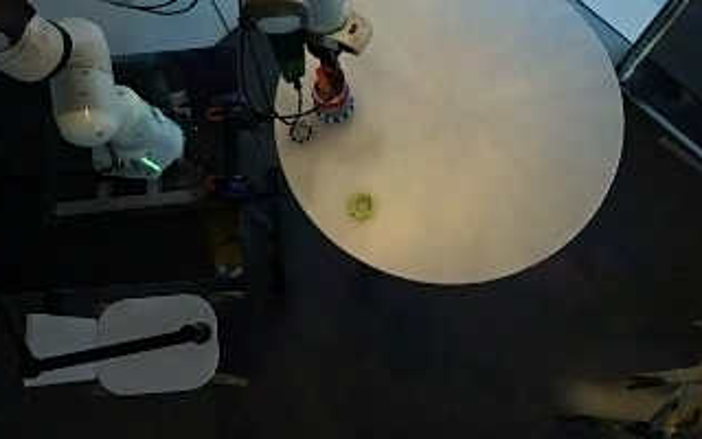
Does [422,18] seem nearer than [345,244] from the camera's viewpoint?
No

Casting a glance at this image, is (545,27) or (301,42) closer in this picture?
(301,42)

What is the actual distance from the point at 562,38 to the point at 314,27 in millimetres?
848

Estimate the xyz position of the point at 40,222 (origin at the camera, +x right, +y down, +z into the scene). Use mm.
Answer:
(-780, 8, 1464)

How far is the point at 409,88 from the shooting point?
1502 mm

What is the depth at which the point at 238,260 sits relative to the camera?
4.598 feet

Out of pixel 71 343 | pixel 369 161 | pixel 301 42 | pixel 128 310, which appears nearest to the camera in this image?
pixel 301 42

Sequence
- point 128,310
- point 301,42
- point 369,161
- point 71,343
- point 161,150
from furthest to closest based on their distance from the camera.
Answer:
point 128,310 → point 71,343 → point 369,161 → point 161,150 → point 301,42

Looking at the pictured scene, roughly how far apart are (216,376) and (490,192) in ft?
3.880

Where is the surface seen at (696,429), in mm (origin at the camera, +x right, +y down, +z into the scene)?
(1140, 690, 1842)

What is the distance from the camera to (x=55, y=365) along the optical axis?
0.986 m

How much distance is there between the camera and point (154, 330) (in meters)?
2.035

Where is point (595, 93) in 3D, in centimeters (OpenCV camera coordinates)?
(64.2, -33.1, 146.1)

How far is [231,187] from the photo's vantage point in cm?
138.8

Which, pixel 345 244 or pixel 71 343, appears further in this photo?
pixel 71 343

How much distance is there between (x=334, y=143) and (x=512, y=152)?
0.460 m

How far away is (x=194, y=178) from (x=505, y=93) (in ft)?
2.737

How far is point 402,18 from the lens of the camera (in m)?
1.547

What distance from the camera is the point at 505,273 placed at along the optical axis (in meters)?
1.380

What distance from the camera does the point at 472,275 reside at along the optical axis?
4.545 feet

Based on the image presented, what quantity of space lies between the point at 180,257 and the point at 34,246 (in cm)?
37.5

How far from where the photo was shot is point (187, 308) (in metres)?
2.041

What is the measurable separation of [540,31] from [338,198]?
2.328 ft
